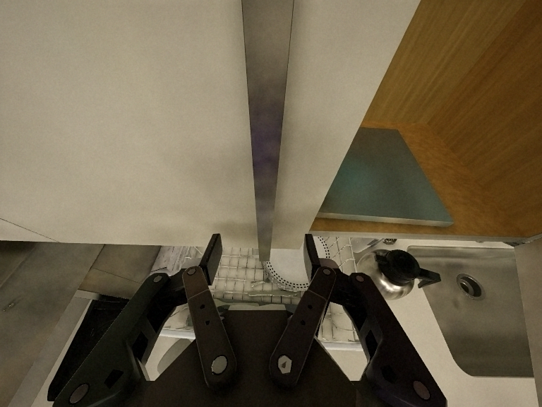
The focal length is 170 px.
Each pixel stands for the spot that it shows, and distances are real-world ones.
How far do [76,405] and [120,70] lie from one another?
129 mm

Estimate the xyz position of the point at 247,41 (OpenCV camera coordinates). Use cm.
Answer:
(-0.6, -4.1, 4.4)

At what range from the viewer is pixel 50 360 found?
1.652 ft

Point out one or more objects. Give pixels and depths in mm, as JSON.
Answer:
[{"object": "silver coffee carafe", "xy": [390, 290], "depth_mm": 549}, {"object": "white wire dish rack", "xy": [341, 346], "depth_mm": 450}, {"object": "cupboard door", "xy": [15, 229], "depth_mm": 214}]

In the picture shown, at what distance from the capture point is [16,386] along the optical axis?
25.2cm

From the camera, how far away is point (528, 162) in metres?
0.253

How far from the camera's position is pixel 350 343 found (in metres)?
0.453

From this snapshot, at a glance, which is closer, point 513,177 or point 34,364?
point 513,177

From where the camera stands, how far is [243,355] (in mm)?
74

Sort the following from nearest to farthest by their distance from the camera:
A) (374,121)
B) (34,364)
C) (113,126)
1. (113,126)
2. (374,121)
3. (34,364)

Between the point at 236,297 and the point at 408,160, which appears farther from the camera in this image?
the point at 236,297

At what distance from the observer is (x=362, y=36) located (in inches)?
2.58

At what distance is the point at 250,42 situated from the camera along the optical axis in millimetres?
44

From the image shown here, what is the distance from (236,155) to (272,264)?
1.967ft

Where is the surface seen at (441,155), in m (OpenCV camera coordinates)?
(0.347, -0.098, 0.352)

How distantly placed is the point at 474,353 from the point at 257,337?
3.635ft

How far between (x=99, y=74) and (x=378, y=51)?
119 mm

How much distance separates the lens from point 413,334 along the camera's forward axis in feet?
1.908
